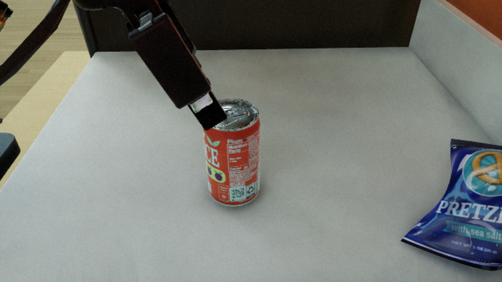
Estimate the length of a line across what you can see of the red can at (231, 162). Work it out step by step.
Actual size ≈ 11.2 cm
Endpoints: (231, 98), (231, 206)
Size in pixels = 206 - 98 = 108 px
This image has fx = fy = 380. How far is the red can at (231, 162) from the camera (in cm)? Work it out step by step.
Depth = focal length · actual size / size in pixels = 380 · 11.2 / 108 = 39.4 cm
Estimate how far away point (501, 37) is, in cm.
49.7
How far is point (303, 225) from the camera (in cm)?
38.6
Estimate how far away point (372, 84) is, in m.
0.61
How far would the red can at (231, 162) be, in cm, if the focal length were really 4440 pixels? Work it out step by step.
Depth = focal length · actual size / size in pixels = 4440 · 11.2 / 108 = 460.4 cm
